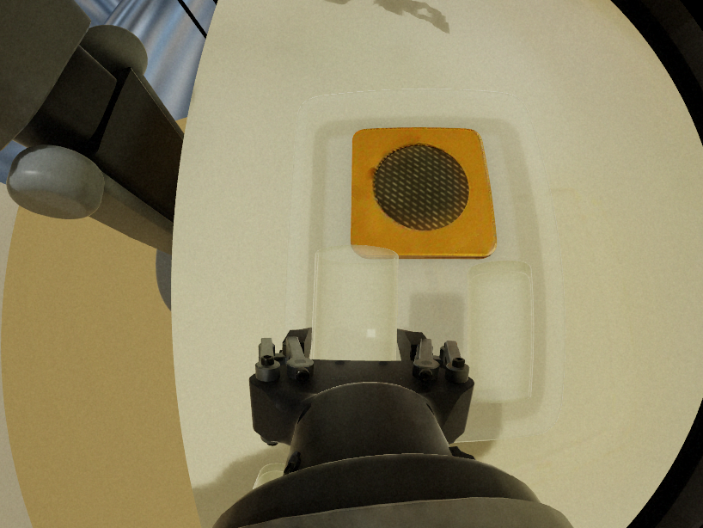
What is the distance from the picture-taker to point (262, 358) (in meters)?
0.113

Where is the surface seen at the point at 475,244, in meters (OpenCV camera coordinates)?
(0.121, -0.020, 0.285)

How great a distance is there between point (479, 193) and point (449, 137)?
0.073 metres

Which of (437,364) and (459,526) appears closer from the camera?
(459,526)

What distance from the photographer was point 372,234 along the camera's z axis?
301 millimetres

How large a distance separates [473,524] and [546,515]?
13mm

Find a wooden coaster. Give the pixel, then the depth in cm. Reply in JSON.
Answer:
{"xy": [443, 175], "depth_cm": 30.5}

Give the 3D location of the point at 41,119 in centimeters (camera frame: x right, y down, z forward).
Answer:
(-33.8, -17.0, 19.2)

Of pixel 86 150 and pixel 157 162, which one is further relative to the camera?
pixel 157 162

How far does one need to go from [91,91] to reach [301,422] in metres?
0.424

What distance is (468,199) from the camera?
0.967 feet

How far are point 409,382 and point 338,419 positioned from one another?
5.4 centimetres

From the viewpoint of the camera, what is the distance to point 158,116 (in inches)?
15.53

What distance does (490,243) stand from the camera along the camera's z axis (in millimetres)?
283

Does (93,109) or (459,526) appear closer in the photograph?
(459,526)

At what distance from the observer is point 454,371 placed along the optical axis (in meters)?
0.113

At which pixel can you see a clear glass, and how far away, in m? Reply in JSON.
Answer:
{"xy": [497, 360], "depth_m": 0.224}

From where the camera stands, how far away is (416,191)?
30.6 cm

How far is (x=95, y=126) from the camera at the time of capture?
10.28 inches
